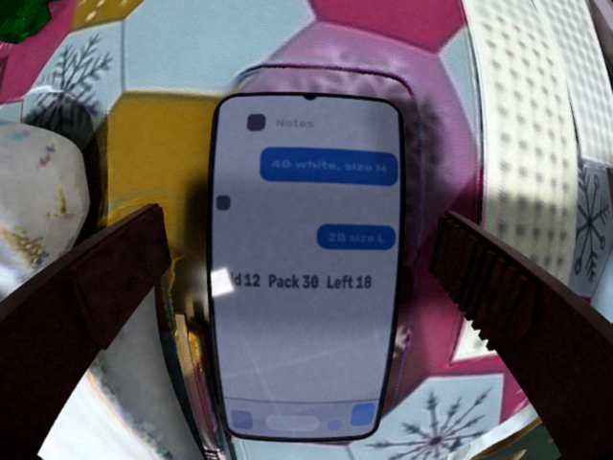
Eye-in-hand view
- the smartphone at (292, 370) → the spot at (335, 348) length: 19 millimetres
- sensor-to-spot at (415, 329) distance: 100 millimetres
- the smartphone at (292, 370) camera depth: 91 millimetres
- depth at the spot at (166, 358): 98 millimetres
